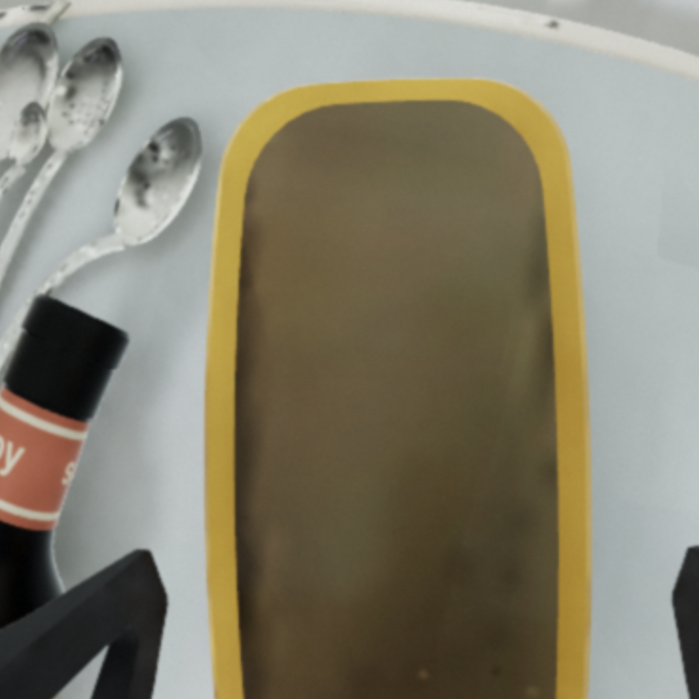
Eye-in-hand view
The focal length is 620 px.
closer one? the dark soy sauce bottle near (48, 394) / the metal spoon near (23, 135)

the dark soy sauce bottle

Where along the depth axis is the surface at (368, 552), counting from the camera?

10.2 cm

am i right that the surface at (105, 347) is further from camera than the surface at (383, 415)
(Y/N)

Y

